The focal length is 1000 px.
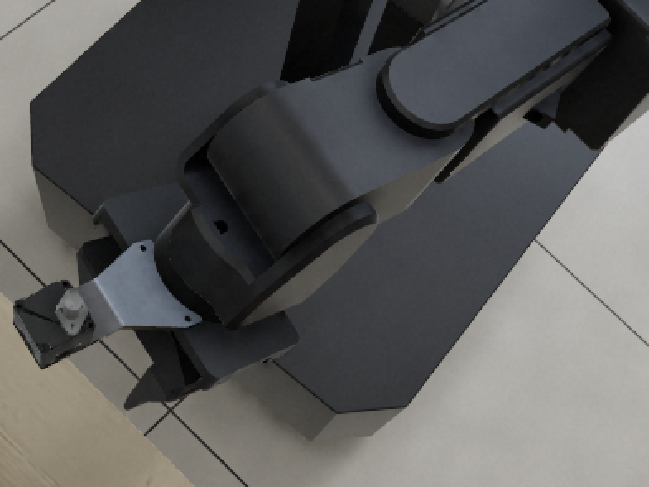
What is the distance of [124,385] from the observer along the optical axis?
1.412m

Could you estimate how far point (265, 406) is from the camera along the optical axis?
4.705ft

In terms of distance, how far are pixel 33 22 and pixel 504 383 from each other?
0.919 m

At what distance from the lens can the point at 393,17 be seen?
1006mm

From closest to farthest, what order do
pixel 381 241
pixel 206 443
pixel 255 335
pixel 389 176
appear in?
1. pixel 389 176
2. pixel 255 335
3. pixel 381 241
4. pixel 206 443

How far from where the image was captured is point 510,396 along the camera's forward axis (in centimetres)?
150.1

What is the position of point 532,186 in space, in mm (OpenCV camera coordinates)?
(279, -76, 1347)

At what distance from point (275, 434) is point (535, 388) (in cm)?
40.6

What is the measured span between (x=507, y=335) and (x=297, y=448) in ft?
1.224

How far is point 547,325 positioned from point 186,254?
1190 millimetres

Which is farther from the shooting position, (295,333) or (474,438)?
(474,438)

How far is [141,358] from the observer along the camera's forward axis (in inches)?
56.25

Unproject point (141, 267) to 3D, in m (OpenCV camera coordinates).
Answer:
(-0.084, 0.011, 0.461)

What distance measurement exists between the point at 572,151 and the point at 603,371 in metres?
0.376

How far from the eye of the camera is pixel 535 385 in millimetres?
1514

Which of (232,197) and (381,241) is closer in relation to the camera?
(232,197)

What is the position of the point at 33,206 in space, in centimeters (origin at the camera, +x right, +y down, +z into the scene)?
(-42.8, -5.4, 148.2)

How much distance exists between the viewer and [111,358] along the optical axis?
142.2cm

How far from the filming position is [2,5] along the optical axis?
5.209 ft

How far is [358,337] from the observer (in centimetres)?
123.2

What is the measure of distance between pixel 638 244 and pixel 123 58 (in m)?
0.869

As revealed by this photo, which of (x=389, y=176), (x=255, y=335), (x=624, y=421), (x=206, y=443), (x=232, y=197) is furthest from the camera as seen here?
(x=624, y=421)
